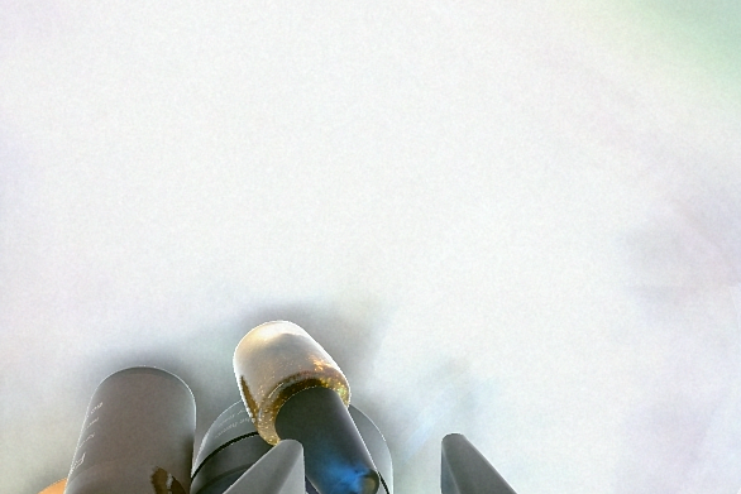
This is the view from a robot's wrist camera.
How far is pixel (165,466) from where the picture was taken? 0.258 metres or so.
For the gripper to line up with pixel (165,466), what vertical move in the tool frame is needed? Pixel (165,466) is 0.037 metres down.
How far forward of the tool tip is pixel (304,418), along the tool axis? Looks like 0.056 metres.
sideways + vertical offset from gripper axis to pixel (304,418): Move the gripper 0.023 metres left and 0.020 metres down.
